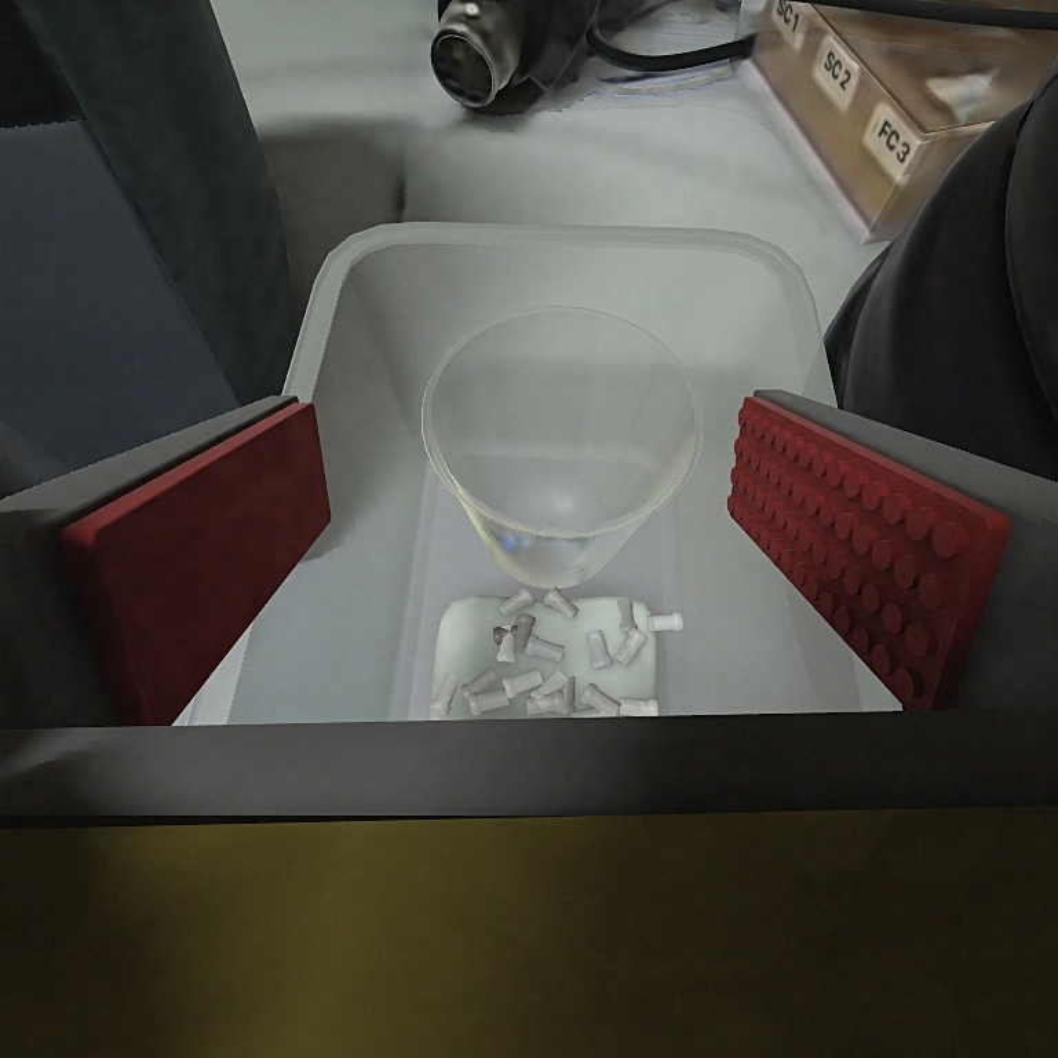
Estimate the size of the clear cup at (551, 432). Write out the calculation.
Real span ≈ 6.5 cm
Edge pixels: (468, 516), (650, 334)
Apparent span = √((650 − 468)² + (516 − 334)²) = 257 px
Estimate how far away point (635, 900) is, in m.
0.02
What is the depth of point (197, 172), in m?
0.14
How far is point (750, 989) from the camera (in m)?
0.01
